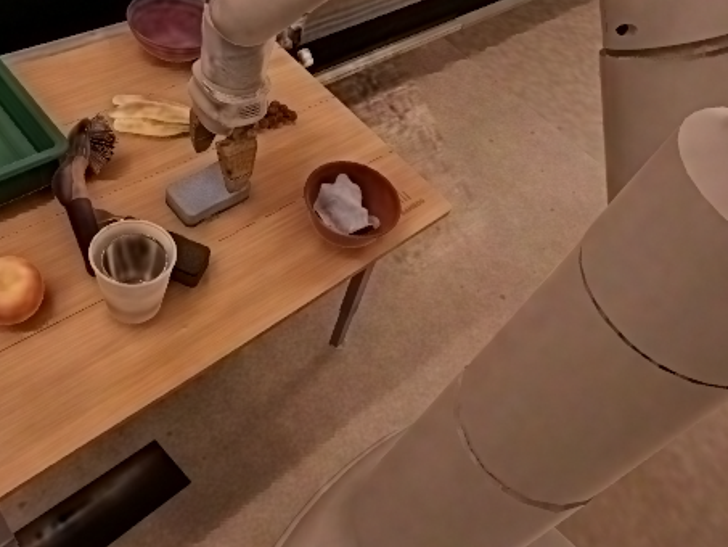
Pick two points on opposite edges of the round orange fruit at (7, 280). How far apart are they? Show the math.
Actual size ≈ 7.8 cm
Edge pixels: (7, 255), (7, 324)
Size in pixels = 324 − 255 = 69 px
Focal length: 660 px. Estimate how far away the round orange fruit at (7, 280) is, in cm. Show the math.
Depth = focal length × actual size / size in pixels = 660 × 7.8 / 69 = 74.6 cm
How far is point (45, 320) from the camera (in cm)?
77.7
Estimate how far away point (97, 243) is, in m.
0.74
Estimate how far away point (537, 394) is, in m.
0.48
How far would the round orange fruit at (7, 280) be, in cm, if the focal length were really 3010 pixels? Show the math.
Depth = focal length × actual size / size in pixels = 3010 × 7.8 / 69 = 340.3 cm
